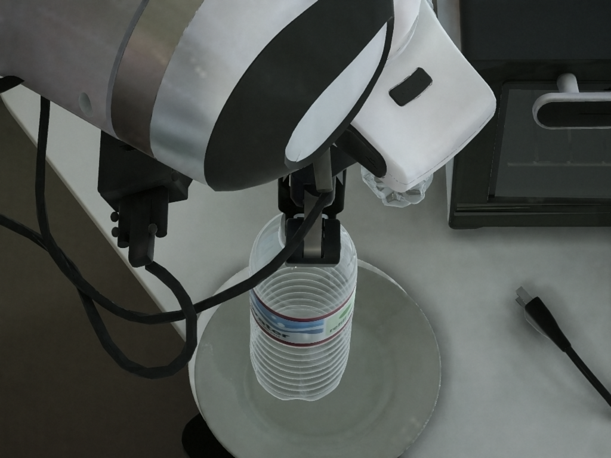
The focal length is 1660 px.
i need the depth for the black power cord at pixel 551,327
a: 66 cm
b: 116 cm
Answer: b
Tell me the distance from the camera to the spot at 544,271.
a: 120 cm
b: 180 cm
c: 54 cm
d: 81 cm
Answer: a
What's the camera's distance to the spot at 484,60?
a: 51 cm
b: 73 cm
c: 151 cm
d: 105 cm
Answer: d
How far from the camera would you say the spot at 525,2 is?
a: 69 cm
b: 107 cm
Answer: b
The black power cord at pixel 551,327 to the spot at 379,276, how far?
a: 7 cm
b: 13 cm
c: 24 cm
d: 4 cm
Answer: b
Give the 3D distance separating the spot at 18,168 and the spot at 525,2.
a: 44 cm
b: 27 cm
c: 71 cm
d: 116 cm
Answer: d
